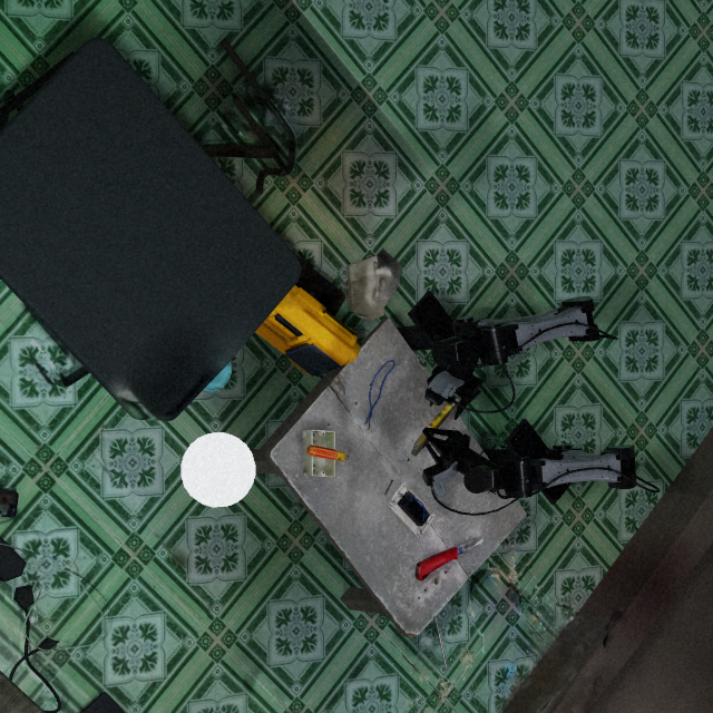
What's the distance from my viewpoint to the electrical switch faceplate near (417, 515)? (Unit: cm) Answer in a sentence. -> Looking through the camera, the electrical switch faceplate near (417, 515) is about 458 centimeters away.
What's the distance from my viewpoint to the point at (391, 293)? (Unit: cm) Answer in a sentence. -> Looking through the camera, the point at (391, 293) is about 487 centimeters away.
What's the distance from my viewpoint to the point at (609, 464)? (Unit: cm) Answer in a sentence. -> Looking through the camera, the point at (609, 464) is about 438 centimeters away.
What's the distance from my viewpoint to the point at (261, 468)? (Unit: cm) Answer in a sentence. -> Looking through the camera, the point at (261, 468) is about 456 centimeters away.
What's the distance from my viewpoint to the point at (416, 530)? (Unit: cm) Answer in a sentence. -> Looking through the camera, the point at (416, 530) is about 460 centimeters away.
